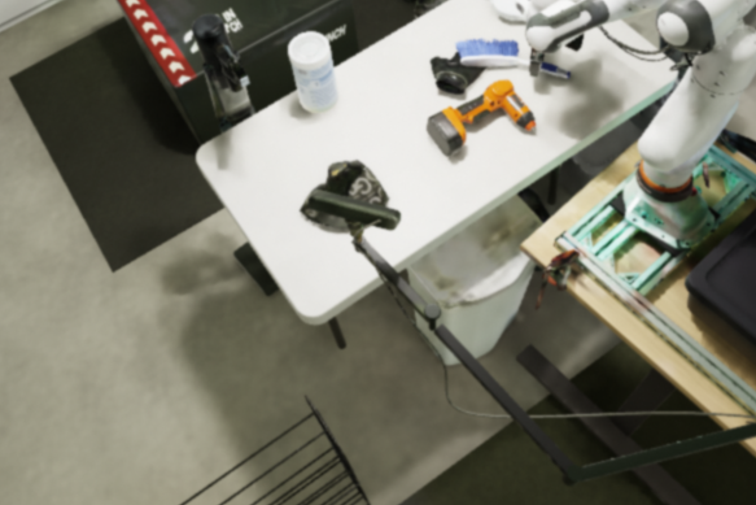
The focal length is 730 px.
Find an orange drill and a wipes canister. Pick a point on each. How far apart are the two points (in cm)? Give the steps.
Orange drill: at (502, 96), depth ≈ 191.5 cm
Wipes canister: at (324, 90), depth ≈ 194.8 cm
Difference across the image ≈ 46.4 cm
Depth difference = 194.8 - 191.5 = 3.3 cm
Total distance = √(difference across the image² + depth difference²) = √(46.4² + 3.3²) = 46.5 cm
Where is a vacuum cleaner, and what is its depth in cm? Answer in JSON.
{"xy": [218, 55], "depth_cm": 178.7}
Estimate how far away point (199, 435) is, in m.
2.480
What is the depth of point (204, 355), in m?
2.621
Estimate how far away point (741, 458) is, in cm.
226.6
